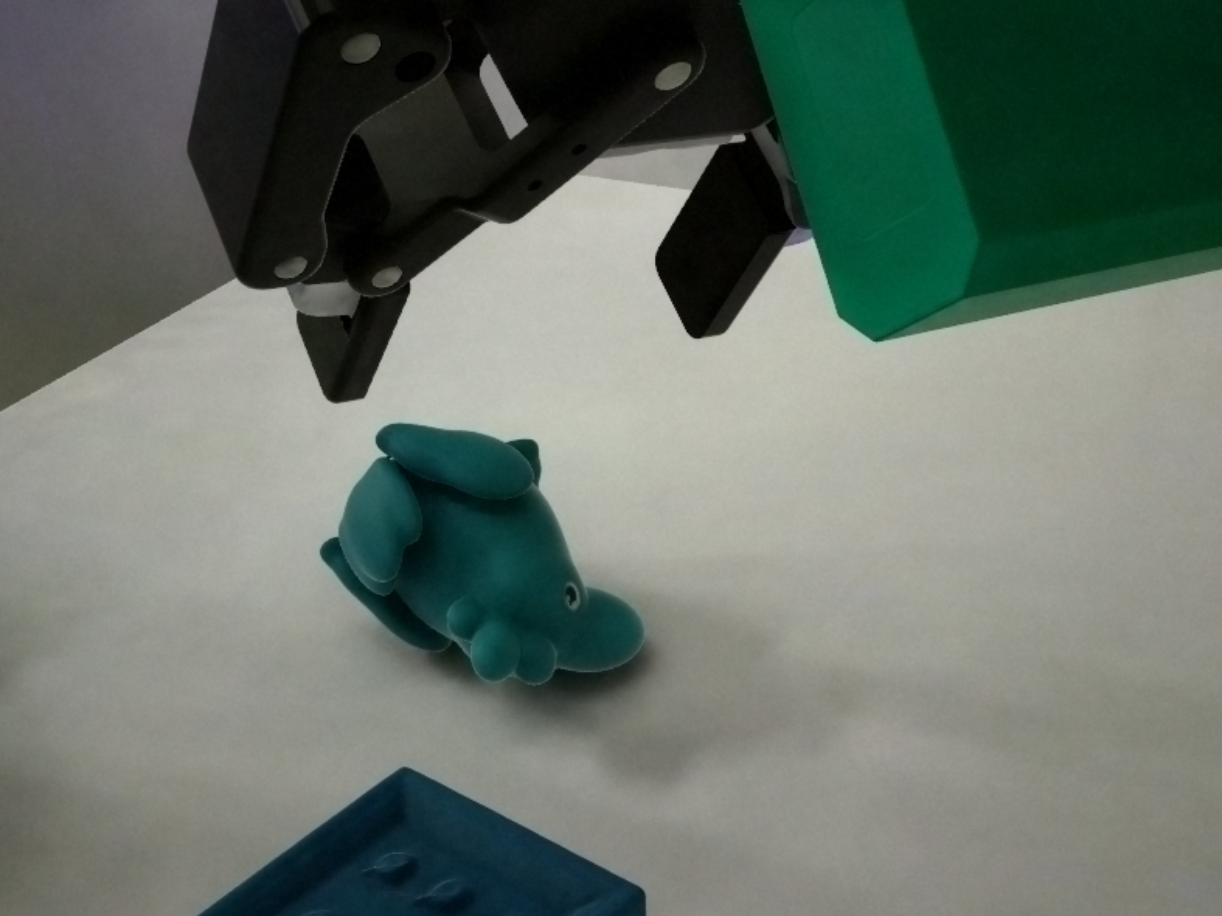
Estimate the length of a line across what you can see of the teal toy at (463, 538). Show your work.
Physical size ≈ 7.6 cm
Edges: (355, 485), (644, 627)
Size in the image = √((644 − 355)² + (627 − 485)²) = 322 px
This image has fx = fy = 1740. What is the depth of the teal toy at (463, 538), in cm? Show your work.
Distance = focal length × physical size / size in the image = 1740 × 7.6 / 322 = 41.1 cm
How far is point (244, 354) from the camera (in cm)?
59.1
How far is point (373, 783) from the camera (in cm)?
38.5
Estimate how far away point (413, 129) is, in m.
0.27
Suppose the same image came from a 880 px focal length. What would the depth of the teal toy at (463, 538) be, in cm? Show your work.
Distance = focal length × physical size / size in the image = 880 × 7.6 / 322 = 20.8 cm
